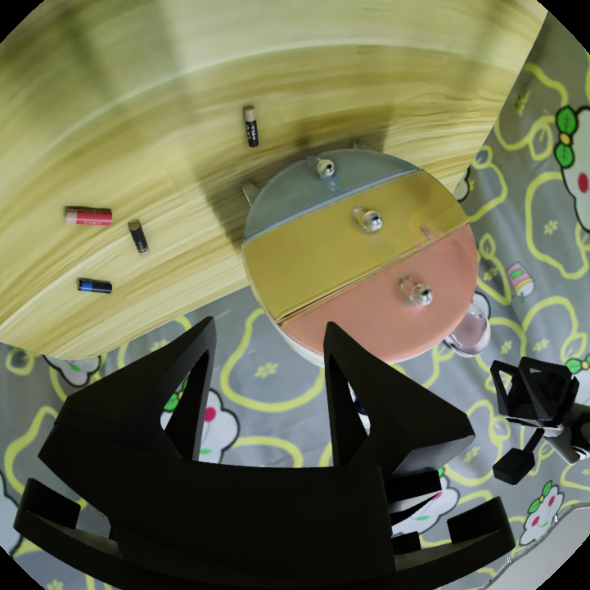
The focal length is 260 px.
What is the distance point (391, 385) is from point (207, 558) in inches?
2.27

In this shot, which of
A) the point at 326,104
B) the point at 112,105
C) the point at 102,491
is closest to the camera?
the point at 102,491

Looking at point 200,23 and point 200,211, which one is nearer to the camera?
point 200,23

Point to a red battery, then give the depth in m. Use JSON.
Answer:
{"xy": [101, 217], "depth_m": 0.199}

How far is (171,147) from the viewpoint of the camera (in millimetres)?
193

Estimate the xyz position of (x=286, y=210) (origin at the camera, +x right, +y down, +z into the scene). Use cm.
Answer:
(-0.8, -8.0, 24.1)

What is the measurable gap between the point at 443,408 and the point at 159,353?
79mm

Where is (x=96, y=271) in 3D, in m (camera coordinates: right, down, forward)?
(-0.250, -0.030, 0.267)

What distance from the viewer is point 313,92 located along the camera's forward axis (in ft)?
0.670

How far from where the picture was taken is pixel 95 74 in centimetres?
9.8

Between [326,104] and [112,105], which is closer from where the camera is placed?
[112,105]

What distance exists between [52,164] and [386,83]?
33.9 centimetres

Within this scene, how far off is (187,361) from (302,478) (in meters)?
0.056

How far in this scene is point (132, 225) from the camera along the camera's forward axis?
0.784 feet

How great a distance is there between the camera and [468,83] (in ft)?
0.778

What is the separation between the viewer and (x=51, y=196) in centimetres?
15.5

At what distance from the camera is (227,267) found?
0.423 metres

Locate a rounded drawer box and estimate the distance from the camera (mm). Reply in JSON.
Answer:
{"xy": [306, 231], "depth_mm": 232}

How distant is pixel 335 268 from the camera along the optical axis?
0.219 meters
